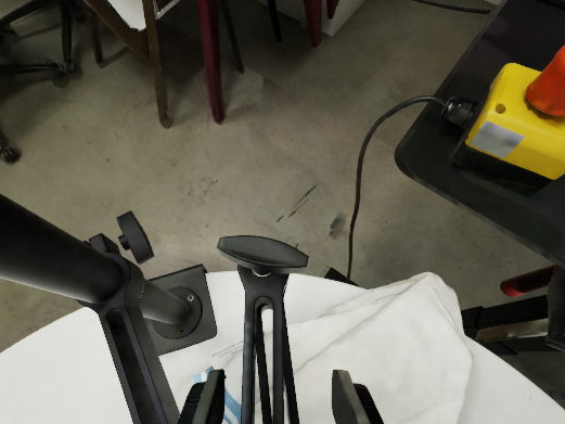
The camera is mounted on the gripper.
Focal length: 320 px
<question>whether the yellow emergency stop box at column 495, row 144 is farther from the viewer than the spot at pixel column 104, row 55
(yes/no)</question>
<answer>no</answer>
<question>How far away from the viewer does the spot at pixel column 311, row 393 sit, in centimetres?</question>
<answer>Somewhere near 29.3 cm.</answer>
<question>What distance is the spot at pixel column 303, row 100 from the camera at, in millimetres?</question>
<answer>That's 1385 mm.</answer>
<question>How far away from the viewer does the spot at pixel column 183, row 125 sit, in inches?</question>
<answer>51.8 in.</answer>
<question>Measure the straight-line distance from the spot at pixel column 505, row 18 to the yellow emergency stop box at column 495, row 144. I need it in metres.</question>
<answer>The distance is about 0.241 m.</answer>
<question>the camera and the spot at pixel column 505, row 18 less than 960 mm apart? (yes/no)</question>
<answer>yes</answer>
